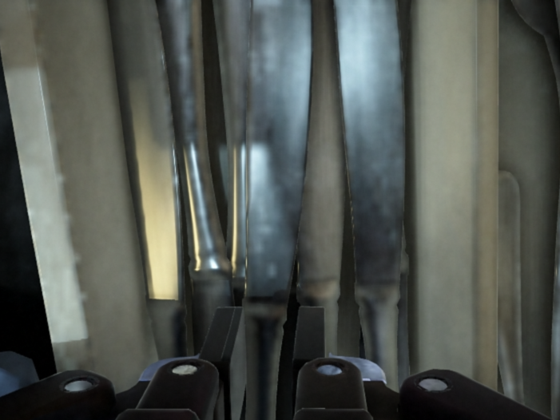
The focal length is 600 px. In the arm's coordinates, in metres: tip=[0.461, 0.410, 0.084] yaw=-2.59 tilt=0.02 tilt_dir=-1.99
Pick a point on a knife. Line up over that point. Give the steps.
Knife: pixel (367, 68)
Where the gripper would land: (272, 332)
Offset right in the image ≈ 0.025 m
Offset up in the image ≈ 0.071 m
Image right, in the arm's axes = (cos(yaw), sin(yaw)) = (cos(-2.59), sin(-2.59)) = (-0.852, -0.524)
Image up, in the arm's axes = (-sin(yaw), cos(yaw)) = (0.524, -0.852)
Move = offset right × image right + offset up × image up = 0.025 × (-0.852, -0.524) + 0.071 × (0.524, -0.852) = (0.016, -0.074) m
Target = tip + move = (0.461, 0.410) + (0.016, -0.074) = (0.477, 0.336) m
Length of the move = √(0.016² + (-0.074)²) = 0.076 m
Lined up already (within 0.02 m)? 0.076 ≥ 0.02, so no
